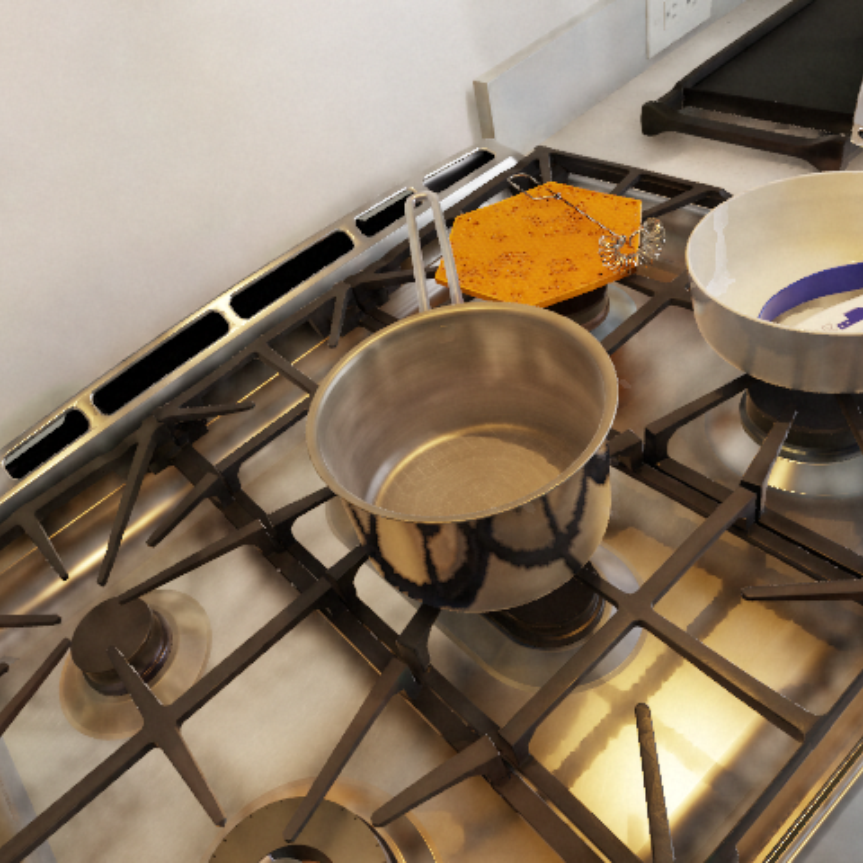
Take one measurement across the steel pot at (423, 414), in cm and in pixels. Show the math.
Physical size ≈ 18.7 cm
Edge pixels: (359, 341), (593, 551)
Apparent size = √((593 - 359)² + (551 - 341)²) = 314 px
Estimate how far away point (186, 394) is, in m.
0.684
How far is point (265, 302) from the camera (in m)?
0.758
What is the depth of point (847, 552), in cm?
45.2
